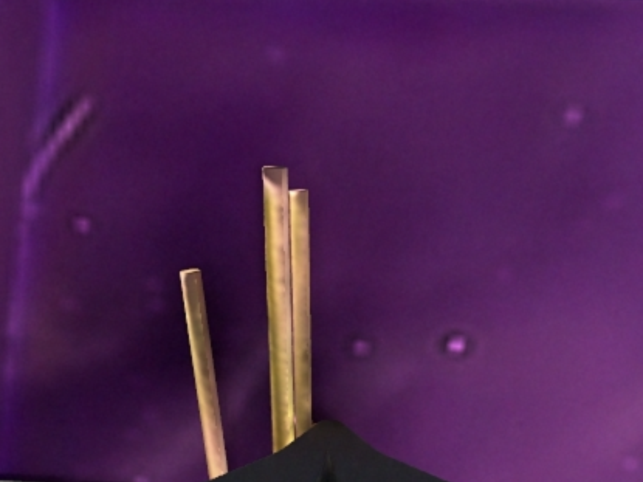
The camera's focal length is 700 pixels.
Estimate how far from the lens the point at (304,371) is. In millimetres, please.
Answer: 127 millimetres
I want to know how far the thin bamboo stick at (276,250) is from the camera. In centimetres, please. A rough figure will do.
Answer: 12 centimetres
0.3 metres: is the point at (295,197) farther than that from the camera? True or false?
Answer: false
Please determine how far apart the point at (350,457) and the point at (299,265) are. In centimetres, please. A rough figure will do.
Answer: 4 centimetres
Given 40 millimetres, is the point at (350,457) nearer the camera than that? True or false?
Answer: false
